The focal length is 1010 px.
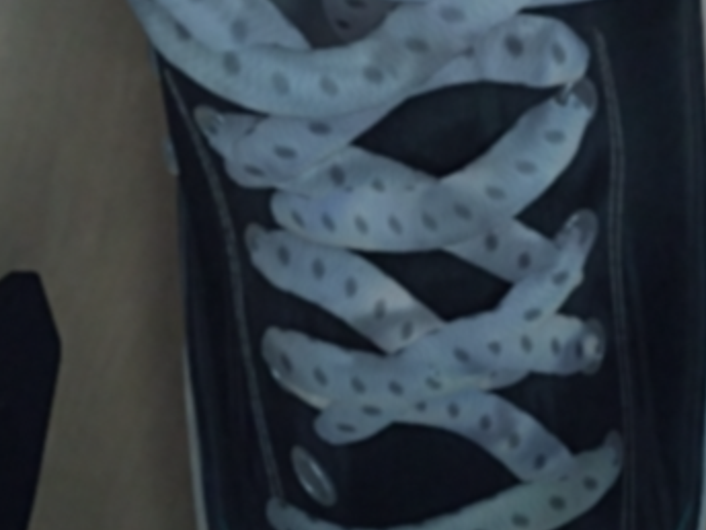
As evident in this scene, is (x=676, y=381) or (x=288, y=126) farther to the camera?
(x=676, y=381)

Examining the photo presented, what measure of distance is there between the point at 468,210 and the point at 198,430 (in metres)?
0.066

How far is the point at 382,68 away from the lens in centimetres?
9.9

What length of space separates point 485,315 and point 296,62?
4.2 cm

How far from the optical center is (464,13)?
0.091m

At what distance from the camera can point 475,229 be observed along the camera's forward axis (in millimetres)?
110

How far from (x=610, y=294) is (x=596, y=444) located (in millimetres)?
21

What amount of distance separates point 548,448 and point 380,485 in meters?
0.023

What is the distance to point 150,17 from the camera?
96 millimetres

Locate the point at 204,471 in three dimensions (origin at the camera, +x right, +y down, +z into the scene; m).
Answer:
(-0.022, 0.030, 0.157)

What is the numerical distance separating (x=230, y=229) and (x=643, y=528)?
0.246 ft

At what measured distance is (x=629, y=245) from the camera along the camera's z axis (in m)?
0.135

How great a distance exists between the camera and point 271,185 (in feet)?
0.370

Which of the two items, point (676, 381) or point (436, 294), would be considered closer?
point (436, 294)

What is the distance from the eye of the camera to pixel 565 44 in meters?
0.101

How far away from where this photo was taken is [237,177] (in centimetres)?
11.5

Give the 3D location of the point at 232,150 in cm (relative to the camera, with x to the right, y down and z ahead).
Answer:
(-1.3, -1.3, 11.2)

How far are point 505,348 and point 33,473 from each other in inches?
2.20

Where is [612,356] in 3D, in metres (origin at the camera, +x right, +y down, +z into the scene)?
(0.036, 0.012, 0.140)

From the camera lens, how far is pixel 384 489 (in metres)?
0.137
